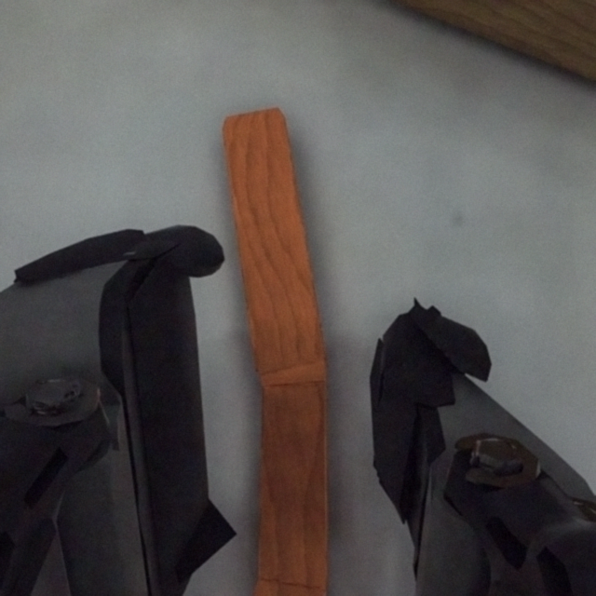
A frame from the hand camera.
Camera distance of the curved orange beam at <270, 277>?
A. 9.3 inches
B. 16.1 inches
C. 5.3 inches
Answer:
C
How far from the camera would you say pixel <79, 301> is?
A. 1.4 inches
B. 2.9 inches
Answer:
B
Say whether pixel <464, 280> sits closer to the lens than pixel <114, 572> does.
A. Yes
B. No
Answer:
B
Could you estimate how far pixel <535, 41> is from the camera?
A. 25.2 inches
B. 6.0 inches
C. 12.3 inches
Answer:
B
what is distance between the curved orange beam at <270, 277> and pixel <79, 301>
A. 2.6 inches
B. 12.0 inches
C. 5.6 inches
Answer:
A
